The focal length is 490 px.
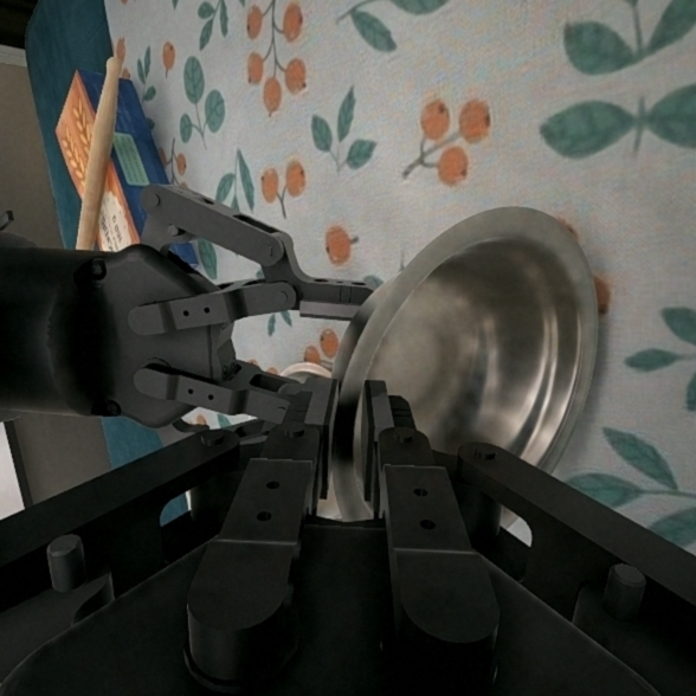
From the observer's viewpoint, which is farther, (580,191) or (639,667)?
(580,191)

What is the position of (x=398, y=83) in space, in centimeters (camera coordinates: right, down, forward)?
(2.8, -14.5, 27.2)

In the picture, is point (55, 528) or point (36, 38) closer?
point (55, 528)

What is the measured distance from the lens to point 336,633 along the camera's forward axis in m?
0.065

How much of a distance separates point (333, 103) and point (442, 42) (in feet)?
0.262

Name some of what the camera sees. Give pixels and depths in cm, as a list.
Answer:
- wooden stick (100, 156): 42.4 cm

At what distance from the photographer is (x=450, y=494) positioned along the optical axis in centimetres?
8.7

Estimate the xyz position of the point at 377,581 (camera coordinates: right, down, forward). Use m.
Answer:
(0.004, 0.036, 0.074)

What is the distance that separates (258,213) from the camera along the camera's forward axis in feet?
1.238

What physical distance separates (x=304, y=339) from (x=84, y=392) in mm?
183

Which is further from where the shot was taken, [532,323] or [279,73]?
[279,73]

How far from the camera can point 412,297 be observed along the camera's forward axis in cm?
19.9

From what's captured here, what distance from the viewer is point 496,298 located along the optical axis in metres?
0.209

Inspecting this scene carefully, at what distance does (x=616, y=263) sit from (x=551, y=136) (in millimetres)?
64

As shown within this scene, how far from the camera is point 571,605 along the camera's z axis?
9.0 centimetres

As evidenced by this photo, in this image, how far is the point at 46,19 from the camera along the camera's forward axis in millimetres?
591

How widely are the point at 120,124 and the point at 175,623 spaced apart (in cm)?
48.6

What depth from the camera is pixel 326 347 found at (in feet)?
1.161
